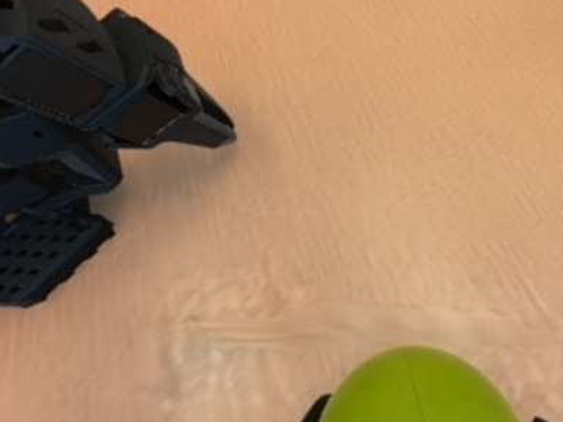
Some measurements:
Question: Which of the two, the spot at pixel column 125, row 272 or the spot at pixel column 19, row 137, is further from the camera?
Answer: spot at pixel column 125, row 272

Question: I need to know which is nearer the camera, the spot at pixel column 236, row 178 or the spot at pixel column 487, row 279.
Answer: spot at pixel column 487, row 279

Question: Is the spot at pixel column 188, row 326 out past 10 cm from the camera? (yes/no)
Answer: Yes.

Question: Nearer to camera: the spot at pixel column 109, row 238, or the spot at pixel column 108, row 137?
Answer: spot at pixel column 108, row 137

